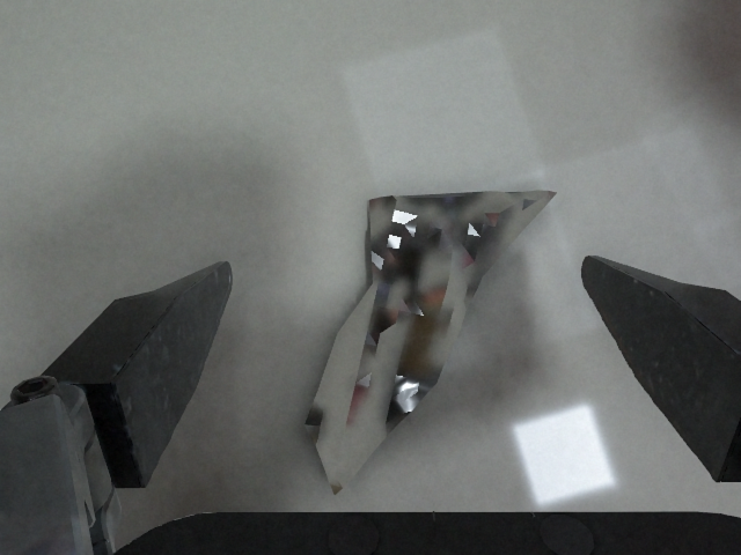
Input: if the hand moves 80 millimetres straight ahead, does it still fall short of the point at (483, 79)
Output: No
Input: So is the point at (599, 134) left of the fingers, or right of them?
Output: Right
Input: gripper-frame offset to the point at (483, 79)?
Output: Right: 3 centimetres, up: 4 centimetres, forward: 5 centimetres
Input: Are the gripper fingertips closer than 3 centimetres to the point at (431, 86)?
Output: No
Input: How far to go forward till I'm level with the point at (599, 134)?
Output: Around 4 centimetres
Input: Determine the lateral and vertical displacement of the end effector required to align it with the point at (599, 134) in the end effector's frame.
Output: Right: 6 centimetres, up: 3 centimetres
